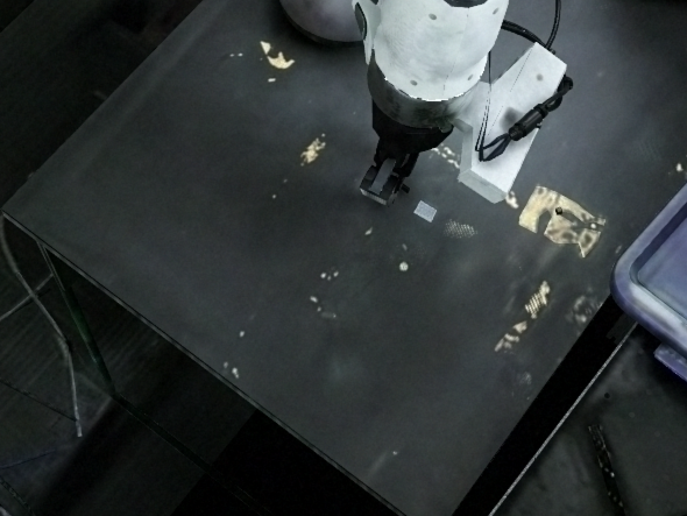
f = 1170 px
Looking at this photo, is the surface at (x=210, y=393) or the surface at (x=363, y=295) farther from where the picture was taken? That would be the surface at (x=210, y=393).
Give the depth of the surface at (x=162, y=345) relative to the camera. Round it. I'd estimate 182 cm.
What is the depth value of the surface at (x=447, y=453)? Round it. Maybe 102 cm.
